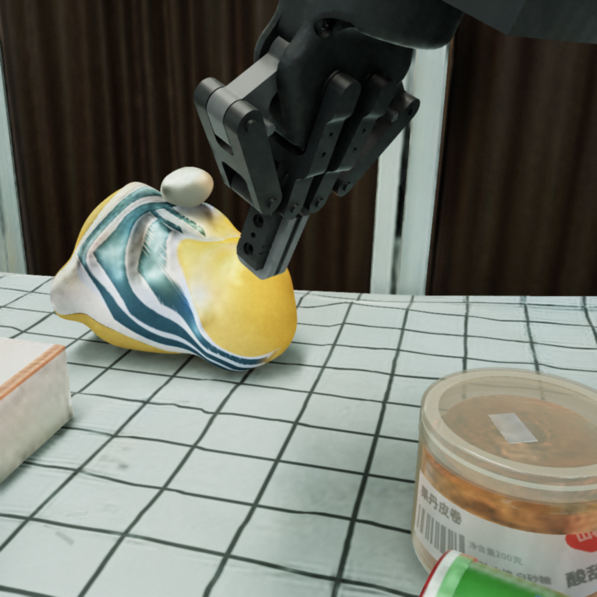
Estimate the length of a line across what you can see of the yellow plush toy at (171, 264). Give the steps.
True size ~ 15.5 cm
Edges: (86, 219), (295, 330)
Apparent size = sqrt((295 - 86)**2 + (330 - 219)**2) = 237 px
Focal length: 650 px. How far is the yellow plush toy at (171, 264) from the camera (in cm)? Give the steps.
Depth = focal length * true size / apparent size = 650 * 15.5 / 237 = 42.5 cm
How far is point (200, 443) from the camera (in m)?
0.35
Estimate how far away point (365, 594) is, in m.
0.25
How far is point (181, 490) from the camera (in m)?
0.31
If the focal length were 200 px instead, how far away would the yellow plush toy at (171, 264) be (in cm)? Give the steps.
Depth = focal length * true size / apparent size = 200 * 15.5 / 237 = 13.1 cm
